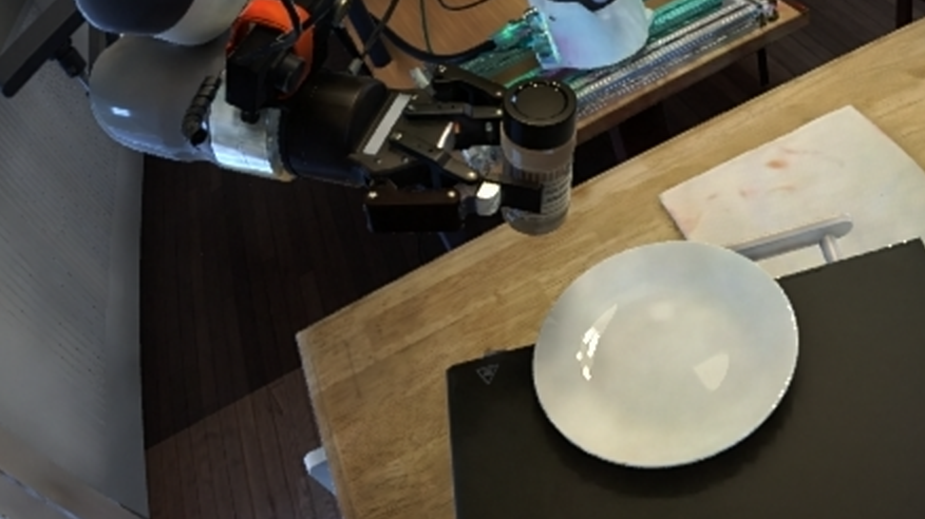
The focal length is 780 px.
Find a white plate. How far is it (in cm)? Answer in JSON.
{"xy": [657, 395], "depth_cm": 48.7}
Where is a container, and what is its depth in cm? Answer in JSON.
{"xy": [529, 161], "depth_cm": 45.2}
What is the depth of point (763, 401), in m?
0.448
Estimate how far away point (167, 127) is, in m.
0.486
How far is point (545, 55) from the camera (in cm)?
108.4
